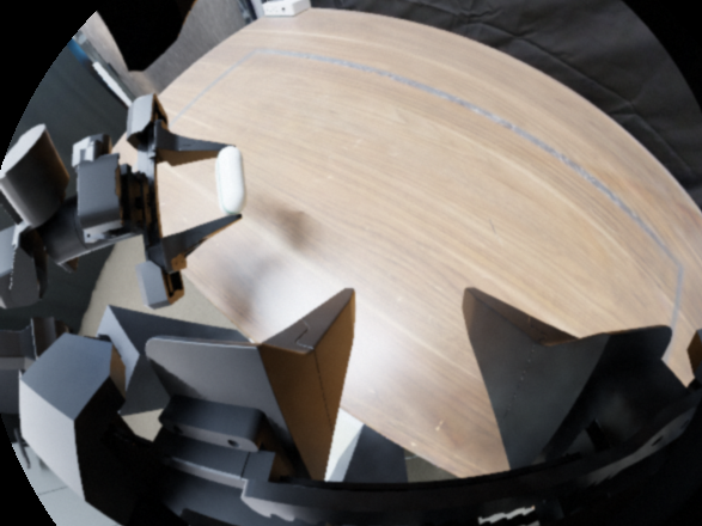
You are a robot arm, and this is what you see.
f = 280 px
How far laterally do the gripper fingers have to travel to be aligned with the white earbud case at x=226, y=161? Give it in inches.
Answer:
left: 5.3 inches
how far is the spot at x=299, y=255 away from the gripper tips
Give it in inches.
Answer:
9.4 inches
Would the gripper have to move left or right to meet the spot at x=493, y=220?
Answer:
right
The white earbud case at x=226, y=161: how far in front of the fingers, along the direction the hand points? Give it in inches.
Answer:
4.3 inches
